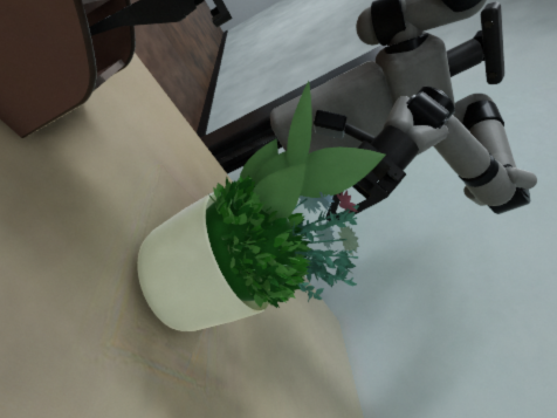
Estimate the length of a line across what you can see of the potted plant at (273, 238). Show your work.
Real span ~ 22.8 cm
Opposite edges: (179, 330), (366, 149)
Apparent span = sqrt((366 - 179)**2 + (330 - 149)**2) = 260 px
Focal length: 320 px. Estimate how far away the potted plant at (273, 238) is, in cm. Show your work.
Depth = focal length * real span / apparent span = 320 * 22.8 / 260 = 28.1 cm
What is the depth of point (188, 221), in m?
0.274
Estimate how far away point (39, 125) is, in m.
0.231
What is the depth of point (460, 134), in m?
0.515
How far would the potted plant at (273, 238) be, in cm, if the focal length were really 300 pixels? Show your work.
Depth = focal length * real span / apparent span = 300 * 22.8 / 260 = 26.3 cm
